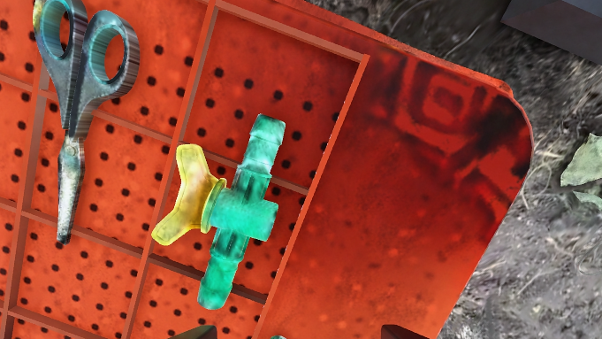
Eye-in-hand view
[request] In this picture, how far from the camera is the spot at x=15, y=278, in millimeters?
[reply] 169 mm
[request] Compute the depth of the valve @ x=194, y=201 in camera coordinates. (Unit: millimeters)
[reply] 133 mm
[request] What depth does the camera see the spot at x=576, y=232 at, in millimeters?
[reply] 380 mm
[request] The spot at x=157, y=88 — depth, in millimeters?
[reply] 144 mm
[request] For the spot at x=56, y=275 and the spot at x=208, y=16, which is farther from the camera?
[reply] the spot at x=56, y=275
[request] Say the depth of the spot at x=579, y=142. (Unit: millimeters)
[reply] 362 mm
